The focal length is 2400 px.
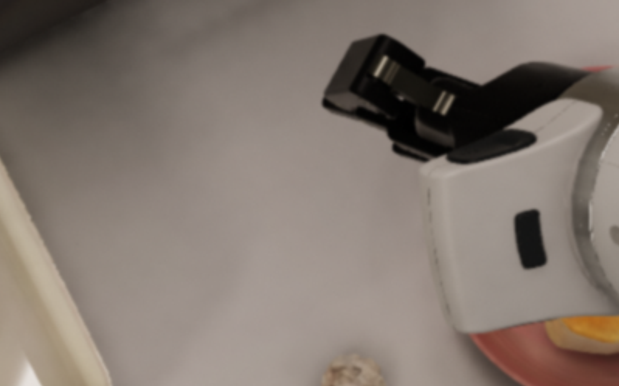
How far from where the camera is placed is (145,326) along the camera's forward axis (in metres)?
1.332

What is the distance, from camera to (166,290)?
133.8cm

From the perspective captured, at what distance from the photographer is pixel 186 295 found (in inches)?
52.65

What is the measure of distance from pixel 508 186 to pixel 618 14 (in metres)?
0.549

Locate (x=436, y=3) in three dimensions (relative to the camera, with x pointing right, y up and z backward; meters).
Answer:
(0.073, 0.109, -1.389)

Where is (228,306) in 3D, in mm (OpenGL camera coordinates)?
(-45, -63, -1336)

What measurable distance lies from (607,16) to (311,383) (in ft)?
0.904

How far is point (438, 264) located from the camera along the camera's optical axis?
0.869 meters

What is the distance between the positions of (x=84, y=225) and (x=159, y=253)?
0.045 meters

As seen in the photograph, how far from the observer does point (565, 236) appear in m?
0.869

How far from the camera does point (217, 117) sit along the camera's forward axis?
1.368m

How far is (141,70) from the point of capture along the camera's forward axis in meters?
1.375

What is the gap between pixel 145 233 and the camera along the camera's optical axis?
1.347 meters

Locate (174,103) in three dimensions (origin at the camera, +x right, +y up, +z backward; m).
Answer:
(-0.077, 0.051, -1.370)

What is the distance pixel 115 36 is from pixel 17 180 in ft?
0.335

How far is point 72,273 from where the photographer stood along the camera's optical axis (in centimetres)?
134.0
